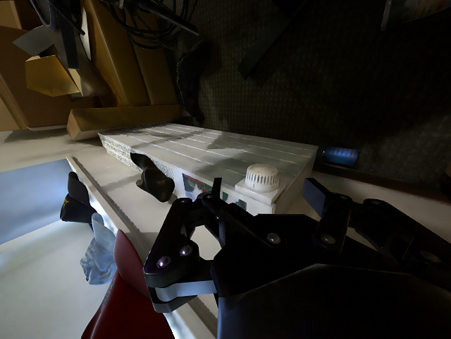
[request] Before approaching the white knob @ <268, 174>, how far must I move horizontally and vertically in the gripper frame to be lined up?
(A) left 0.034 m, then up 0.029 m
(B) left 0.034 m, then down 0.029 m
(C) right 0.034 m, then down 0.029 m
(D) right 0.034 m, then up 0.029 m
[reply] (C) right 0.034 m, then down 0.029 m
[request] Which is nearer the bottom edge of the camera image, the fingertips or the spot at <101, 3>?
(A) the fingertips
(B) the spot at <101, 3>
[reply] (A) the fingertips
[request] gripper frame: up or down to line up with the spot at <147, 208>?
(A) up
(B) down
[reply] (B) down
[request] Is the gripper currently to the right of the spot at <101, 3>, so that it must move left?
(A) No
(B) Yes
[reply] (B) Yes
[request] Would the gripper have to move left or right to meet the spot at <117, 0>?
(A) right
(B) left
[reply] (B) left
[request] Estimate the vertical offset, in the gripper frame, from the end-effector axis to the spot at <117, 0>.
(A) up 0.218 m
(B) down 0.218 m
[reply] (A) up 0.218 m
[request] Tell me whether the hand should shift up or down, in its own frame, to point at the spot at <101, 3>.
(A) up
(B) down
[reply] (A) up
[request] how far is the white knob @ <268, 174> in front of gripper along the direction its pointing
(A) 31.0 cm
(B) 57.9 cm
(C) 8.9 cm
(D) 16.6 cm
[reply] (C) 8.9 cm
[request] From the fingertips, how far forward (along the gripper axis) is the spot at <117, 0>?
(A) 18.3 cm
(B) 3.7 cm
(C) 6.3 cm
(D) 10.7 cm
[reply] (D) 10.7 cm
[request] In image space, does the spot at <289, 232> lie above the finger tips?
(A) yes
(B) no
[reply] (B) no
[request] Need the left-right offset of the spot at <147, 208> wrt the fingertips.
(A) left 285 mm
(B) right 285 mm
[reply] (A) left 285 mm
